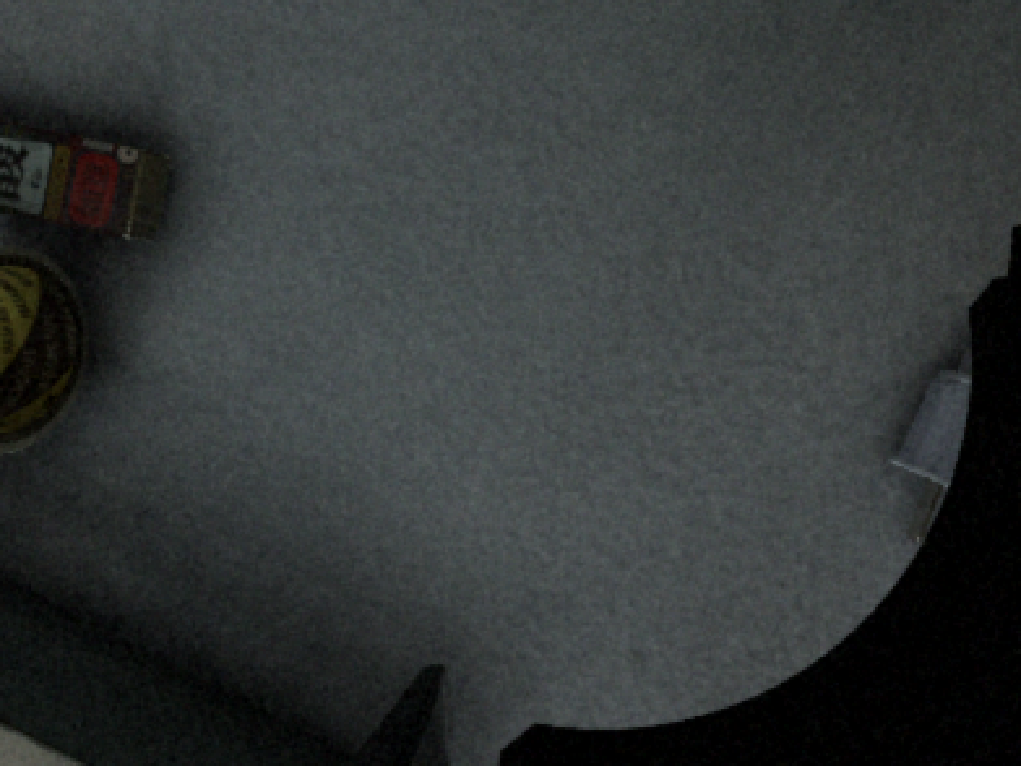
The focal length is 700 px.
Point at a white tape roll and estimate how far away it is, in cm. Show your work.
Location: (32, 389)
Edges: (11, 244), (11, 452)
Span in pixels = 452 − 244 = 208 px
Real span ≈ 5.0 cm
Distance = focal length × real span ÷ span in pixels = 700 × 5.0 ÷ 208 = 16.8 cm
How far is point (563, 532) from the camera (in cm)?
19.4
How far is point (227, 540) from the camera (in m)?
0.194
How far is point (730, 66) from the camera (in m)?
0.191
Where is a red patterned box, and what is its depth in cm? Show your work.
Location: (102, 201)
Edges: (35, 221), (54, 133)
Span in pixels = √((54 − 35)² + (221 − 133)²) = 90 px
Real span ≈ 2.3 cm
Distance = focal length × real span ÷ span in pixels = 700 × 2.3 ÷ 90 = 17.9 cm
